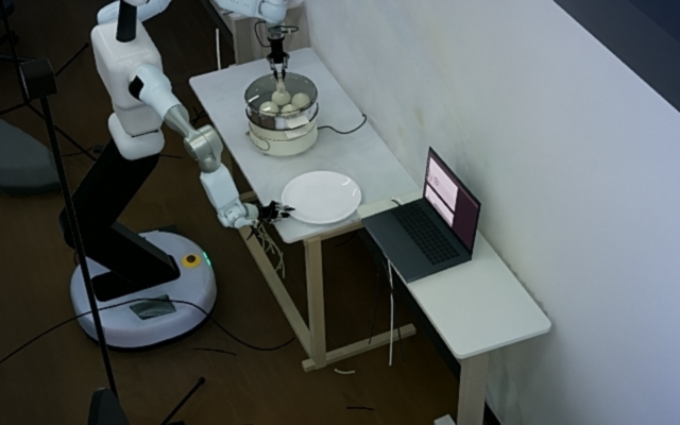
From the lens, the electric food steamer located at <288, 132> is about 4.55 m away.
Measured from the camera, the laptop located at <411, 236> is 4.01 m away.
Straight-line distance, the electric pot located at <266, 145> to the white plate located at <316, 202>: 0.37 m.
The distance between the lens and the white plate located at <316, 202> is 4.43 m.
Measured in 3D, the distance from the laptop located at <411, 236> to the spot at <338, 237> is 1.41 m.
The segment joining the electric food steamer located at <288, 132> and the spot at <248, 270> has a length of 0.94 m.
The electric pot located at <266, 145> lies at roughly 4.63 m from the camera.
